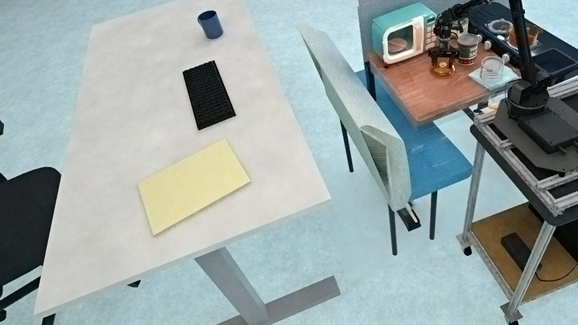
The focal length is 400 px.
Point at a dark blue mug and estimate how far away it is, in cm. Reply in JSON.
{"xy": [208, 24], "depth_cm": 164.2}
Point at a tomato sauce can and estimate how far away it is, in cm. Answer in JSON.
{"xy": [468, 50], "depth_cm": 131.5}
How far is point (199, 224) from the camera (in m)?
1.030
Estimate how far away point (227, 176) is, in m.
1.122
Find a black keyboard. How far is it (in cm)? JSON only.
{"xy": [213, 111], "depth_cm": 132.9}
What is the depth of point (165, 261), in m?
0.968
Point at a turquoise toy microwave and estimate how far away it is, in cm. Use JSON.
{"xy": [405, 39], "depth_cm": 137.4}
